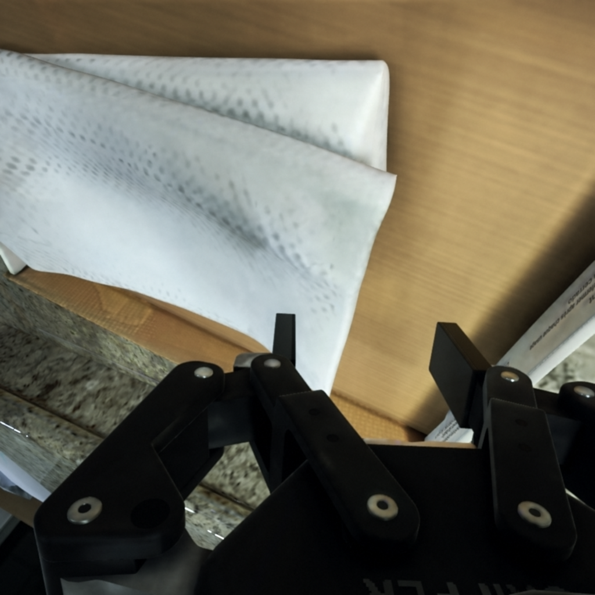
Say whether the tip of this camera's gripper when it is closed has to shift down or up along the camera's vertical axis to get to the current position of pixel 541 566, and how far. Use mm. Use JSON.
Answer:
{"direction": "down", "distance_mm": 27}

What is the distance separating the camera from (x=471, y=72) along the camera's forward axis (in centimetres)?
17.1

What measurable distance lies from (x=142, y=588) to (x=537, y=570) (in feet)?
0.21

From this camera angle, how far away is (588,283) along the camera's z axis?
0.19 m

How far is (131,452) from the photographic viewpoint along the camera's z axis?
88 mm

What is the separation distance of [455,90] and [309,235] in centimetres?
8.2

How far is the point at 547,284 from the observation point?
0.22 metres

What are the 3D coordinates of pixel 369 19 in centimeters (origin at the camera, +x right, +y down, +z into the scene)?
(2.8, -10.9, 17.4)

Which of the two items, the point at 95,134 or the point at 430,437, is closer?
the point at 95,134

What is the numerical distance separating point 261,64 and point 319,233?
78 millimetres

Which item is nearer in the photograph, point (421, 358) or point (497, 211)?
point (497, 211)

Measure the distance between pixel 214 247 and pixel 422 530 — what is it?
0.19m

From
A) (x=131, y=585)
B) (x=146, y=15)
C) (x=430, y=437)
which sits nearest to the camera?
(x=131, y=585)

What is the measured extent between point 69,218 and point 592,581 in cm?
29.5

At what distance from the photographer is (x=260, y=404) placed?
12.0 centimetres

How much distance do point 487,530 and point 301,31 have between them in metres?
0.19

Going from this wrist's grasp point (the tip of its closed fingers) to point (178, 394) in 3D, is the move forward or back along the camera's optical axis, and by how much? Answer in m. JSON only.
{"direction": "back", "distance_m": 0.067}

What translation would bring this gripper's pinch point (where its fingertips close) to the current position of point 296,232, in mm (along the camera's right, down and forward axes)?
(-26, -43, 10)

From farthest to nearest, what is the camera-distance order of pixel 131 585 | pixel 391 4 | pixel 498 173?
pixel 498 173
pixel 391 4
pixel 131 585

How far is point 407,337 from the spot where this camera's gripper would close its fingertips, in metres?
0.13

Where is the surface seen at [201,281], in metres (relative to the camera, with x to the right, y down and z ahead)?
(-0.058, -0.010, 0.268)

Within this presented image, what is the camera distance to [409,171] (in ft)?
0.69

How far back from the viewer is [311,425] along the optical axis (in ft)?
0.30

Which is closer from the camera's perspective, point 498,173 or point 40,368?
point 498,173

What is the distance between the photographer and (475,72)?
171 millimetres

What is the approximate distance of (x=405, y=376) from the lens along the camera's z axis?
0.32 m

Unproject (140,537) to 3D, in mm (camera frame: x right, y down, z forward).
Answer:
(-25, 38, 71)
